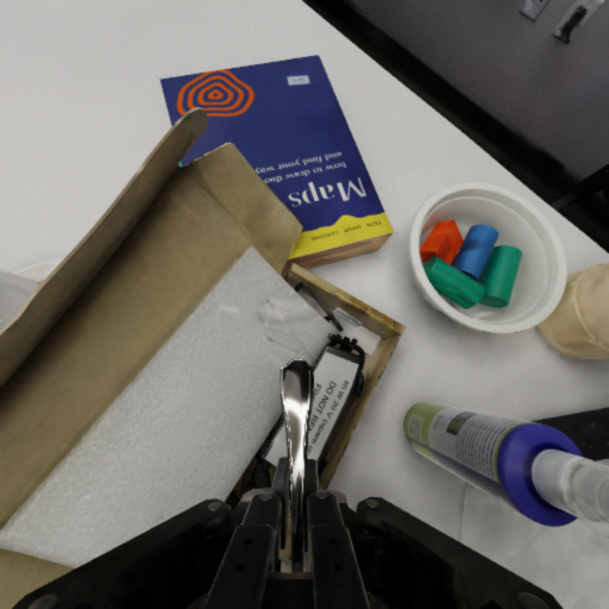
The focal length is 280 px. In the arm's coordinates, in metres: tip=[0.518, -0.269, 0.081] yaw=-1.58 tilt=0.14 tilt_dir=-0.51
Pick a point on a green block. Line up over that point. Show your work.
Green block: at (504, 259)
Where the gripper would land: (292, 440)
Error right in the picture ≈ 0.216 m
Error up in the picture ≈ 0.169 m
Picture right, in the arm's axes = (cos(yaw), sin(yaw)) = (cos(-1.58), sin(-1.58)) = (-0.009, -1.000)
Picture up, in the arm's axes = (-sin(yaw), cos(yaw)) = (1.000, -0.009)
Move = error right × picture right + error up × picture up = 0.216 × (-0.009, -1.000) + 0.169 × (1.000, -0.009) = (0.167, -0.218) m
Goal = tip + move = (0.518, -0.269) + (0.167, -0.218) = (0.685, -0.487) m
Length of the move = √(0.167² + (-0.218)²) = 0.275 m
Lined up already (within 0.02 m)? 0.275 ≥ 0.02, so no
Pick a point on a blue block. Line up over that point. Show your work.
Blue block: at (477, 255)
Where the gripper would land: (292, 440)
Error right in the picture ≈ 0.191 m
Error up in the picture ≈ 0.176 m
Picture right, in the arm's axes = (cos(yaw), sin(yaw)) = (cos(-1.58), sin(-1.58)) = (-0.009, -1.000)
Picture up, in the arm's axes = (-sin(yaw), cos(yaw)) = (1.000, -0.009)
Move = error right × picture right + error up × picture up = 0.191 × (-0.009, -1.000) + 0.176 × (1.000, -0.009) = (0.174, -0.193) m
Goal = tip + move = (0.518, -0.269) + (0.174, -0.193) = (0.692, -0.462) m
Length of the move = √(0.174² + (-0.193)²) = 0.260 m
Lined up already (within 0.02 m)? 0.260 ≥ 0.02, so no
